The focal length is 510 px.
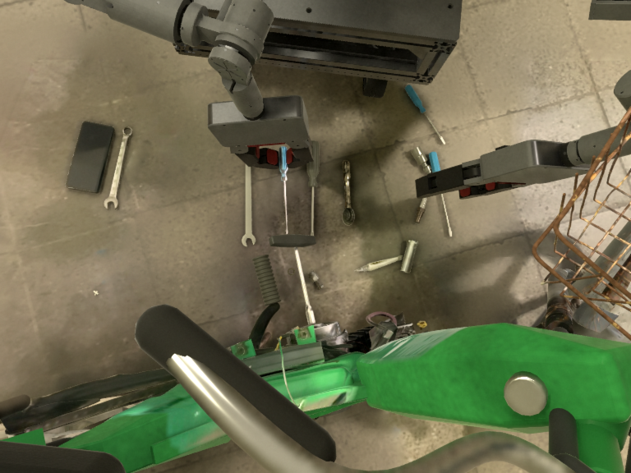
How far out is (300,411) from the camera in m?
0.282

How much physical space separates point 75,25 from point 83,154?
330mm

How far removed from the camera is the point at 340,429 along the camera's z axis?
118.0 centimetres

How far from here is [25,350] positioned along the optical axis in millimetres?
1166

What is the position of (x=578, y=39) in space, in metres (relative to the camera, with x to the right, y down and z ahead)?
(0.672, -0.504, 1.313)

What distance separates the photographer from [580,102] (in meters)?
1.295

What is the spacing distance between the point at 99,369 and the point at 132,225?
337mm

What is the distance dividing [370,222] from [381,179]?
109 millimetres

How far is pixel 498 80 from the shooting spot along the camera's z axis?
129.1 cm

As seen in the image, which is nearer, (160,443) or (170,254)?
(160,443)

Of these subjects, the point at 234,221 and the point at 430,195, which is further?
the point at 234,221

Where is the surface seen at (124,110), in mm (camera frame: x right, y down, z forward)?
(-461, -304, 1237)

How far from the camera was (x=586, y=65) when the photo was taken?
1307mm

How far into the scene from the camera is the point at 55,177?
1.212 m

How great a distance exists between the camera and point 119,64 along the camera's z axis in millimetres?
1249

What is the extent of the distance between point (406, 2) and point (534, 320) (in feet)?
2.598
